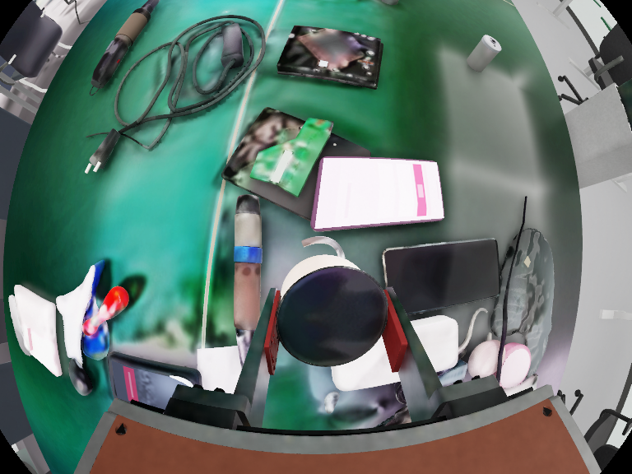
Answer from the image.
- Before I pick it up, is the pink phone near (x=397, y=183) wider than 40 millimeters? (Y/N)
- Y.
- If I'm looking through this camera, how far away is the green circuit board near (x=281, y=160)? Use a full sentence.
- Measured from the camera, the green circuit board near (x=281, y=160) is 268 millimeters away.
